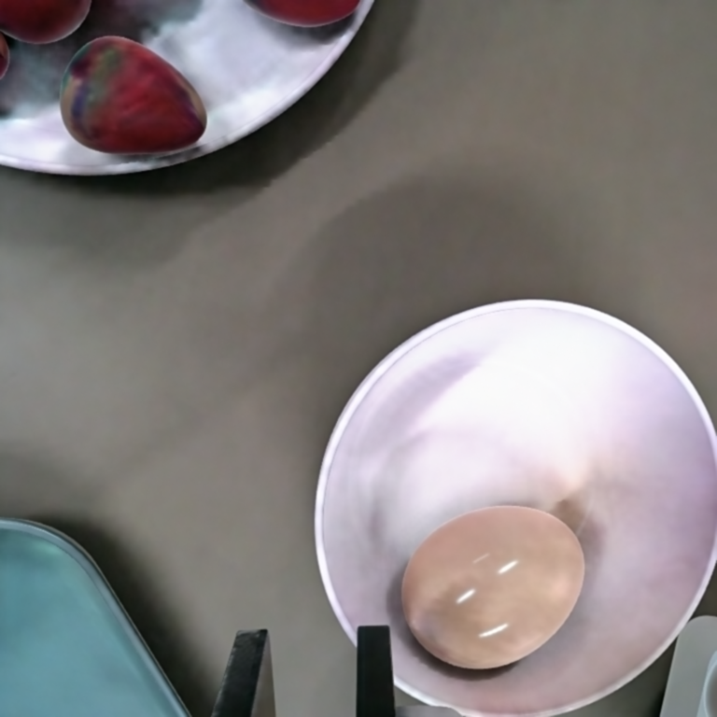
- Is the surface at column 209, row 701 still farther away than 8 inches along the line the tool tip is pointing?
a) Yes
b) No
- b)
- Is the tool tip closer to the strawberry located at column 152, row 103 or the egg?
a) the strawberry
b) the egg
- b)
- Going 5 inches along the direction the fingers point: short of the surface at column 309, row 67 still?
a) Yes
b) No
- b)
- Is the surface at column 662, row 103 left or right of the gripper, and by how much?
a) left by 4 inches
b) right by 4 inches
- b)
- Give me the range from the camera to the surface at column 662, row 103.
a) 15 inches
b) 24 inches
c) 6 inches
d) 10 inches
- d)
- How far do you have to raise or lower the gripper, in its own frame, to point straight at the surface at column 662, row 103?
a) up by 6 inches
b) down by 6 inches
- a)
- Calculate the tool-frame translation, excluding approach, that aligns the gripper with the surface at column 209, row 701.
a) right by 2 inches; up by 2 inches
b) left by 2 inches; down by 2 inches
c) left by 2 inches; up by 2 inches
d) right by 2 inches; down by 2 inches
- b)
